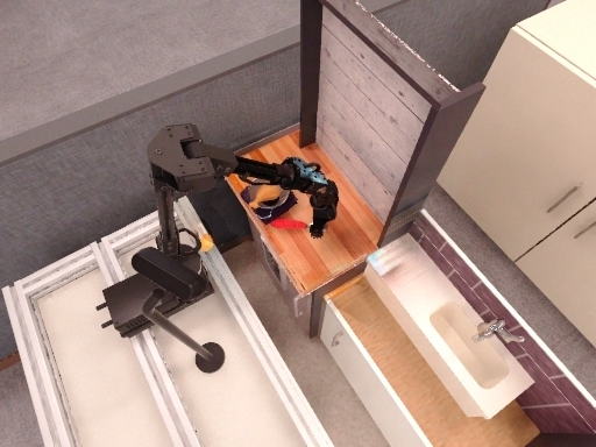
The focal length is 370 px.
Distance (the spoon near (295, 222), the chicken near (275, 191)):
8.5 centimetres
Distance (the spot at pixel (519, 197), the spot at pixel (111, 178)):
118.2 centimetres
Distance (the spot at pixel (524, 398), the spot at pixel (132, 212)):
100.5 centimetres
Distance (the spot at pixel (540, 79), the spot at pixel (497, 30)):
43.2 centimetres
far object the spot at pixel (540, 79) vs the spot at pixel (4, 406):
the spot at pixel (4, 406)
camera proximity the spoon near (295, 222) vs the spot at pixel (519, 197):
the spoon near (295, 222)
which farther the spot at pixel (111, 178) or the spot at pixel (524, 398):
the spot at pixel (111, 178)
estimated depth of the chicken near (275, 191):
85.4 centimetres
